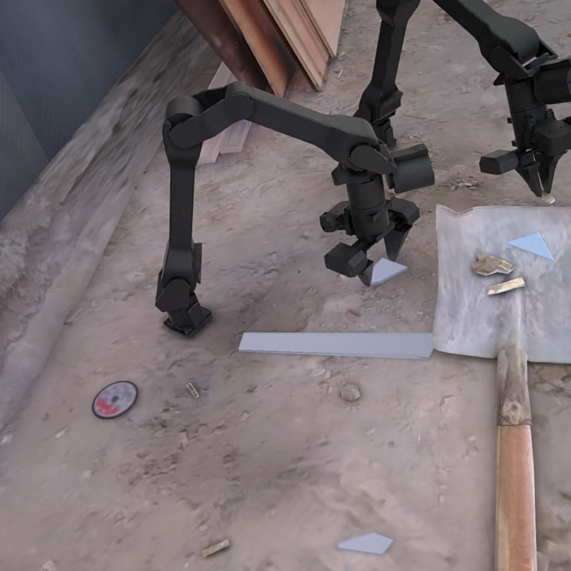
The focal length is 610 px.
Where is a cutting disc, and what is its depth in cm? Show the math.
Position in the image: (112, 402)
Opposite edges: (92, 411), (137, 388)
Apparent span = sqrt((137 - 92)**2 + (411 - 388)**2) = 51 px
Actual span ~ 7.9 cm
Distance from the camera = focal length * actual span / apparent span = 610 * 7.9 / 51 = 94.5 cm
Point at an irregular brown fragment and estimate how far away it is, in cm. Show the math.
Position in the image: (500, 265)
Opposite edges: (476, 262), (510, 271)
Apparent span = sqrt((510 - 476)**2 + (271 - 262)**2) = 35 px
Actual span ~ 5.1 cm
Distance from the camera = focal length * actual span / apparent span = 610 * 5.1 / 35 = 88.9 cm
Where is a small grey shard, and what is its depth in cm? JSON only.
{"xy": [384, 268], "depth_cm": 106.4}
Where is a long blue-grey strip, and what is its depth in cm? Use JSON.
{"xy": [417, 351], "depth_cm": 92.7}
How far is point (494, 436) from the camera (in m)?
0.797
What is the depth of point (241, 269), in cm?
118.3
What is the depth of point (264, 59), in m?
1.623
